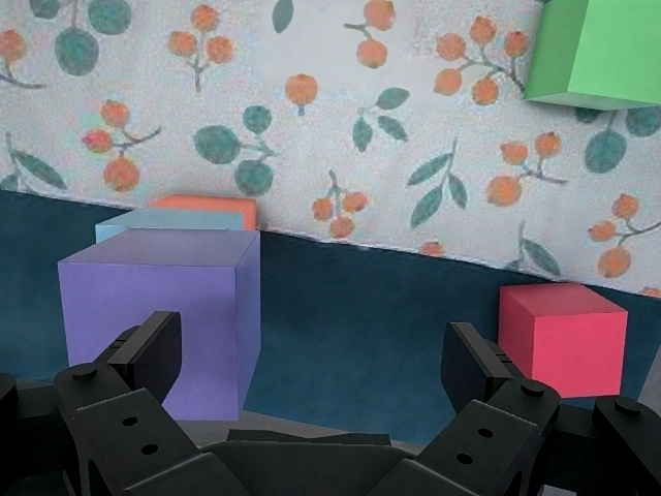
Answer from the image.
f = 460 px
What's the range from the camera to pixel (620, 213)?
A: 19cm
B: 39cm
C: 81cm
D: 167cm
B
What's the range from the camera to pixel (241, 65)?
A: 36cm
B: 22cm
A
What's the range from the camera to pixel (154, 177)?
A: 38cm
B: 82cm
A
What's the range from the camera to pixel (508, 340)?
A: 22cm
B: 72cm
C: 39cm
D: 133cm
C
